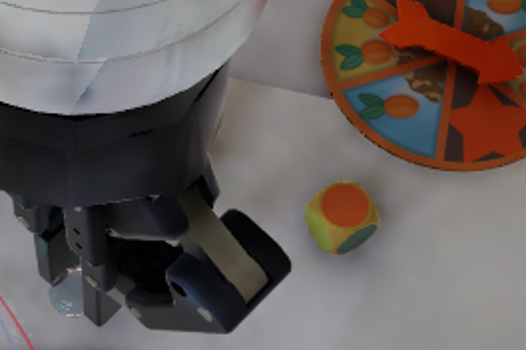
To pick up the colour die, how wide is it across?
2.5 centimetres
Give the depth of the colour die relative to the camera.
51.2 centimetres
